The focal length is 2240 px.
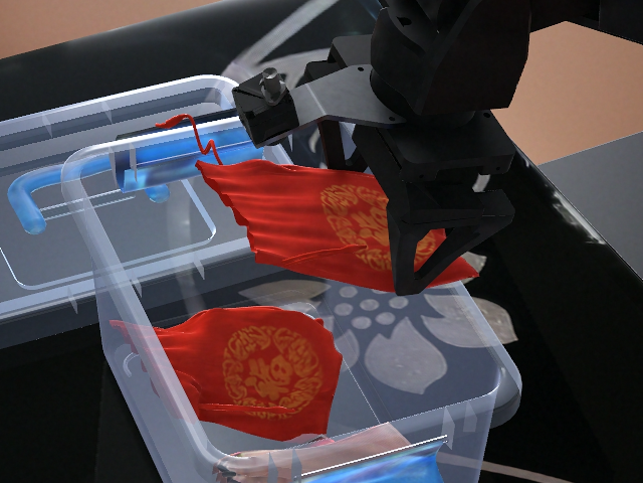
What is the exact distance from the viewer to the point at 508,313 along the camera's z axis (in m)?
1.447

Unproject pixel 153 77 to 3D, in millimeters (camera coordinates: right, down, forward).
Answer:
(-122, -118, 1621)

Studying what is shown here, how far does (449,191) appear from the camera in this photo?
1.144 m

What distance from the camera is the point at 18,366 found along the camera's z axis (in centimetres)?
139.1

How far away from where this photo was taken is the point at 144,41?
1.654 meters

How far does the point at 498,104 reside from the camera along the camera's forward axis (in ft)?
3.713

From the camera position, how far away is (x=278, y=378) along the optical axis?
1.363 m

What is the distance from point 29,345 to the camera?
1.406 metres

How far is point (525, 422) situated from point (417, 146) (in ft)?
0.992

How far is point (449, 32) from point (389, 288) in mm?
168

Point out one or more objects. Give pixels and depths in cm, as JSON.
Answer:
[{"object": "red drawstring pouch", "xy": [297, 220], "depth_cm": 118.7}]

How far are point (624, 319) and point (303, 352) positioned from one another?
220 mm

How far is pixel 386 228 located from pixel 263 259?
97 millimetres

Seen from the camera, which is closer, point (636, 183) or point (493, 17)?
point (493, 17)

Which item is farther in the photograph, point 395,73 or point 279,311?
point 279,311

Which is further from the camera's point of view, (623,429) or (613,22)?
(623,429)

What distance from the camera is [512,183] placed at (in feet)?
5.077

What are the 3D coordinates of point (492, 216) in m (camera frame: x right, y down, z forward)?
(0.088, -0.013, 1.147)
